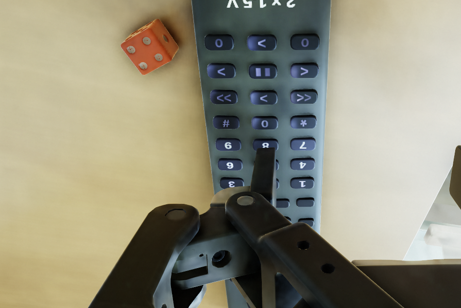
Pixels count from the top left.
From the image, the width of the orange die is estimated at 19 mm.
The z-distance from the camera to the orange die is 158 mm.
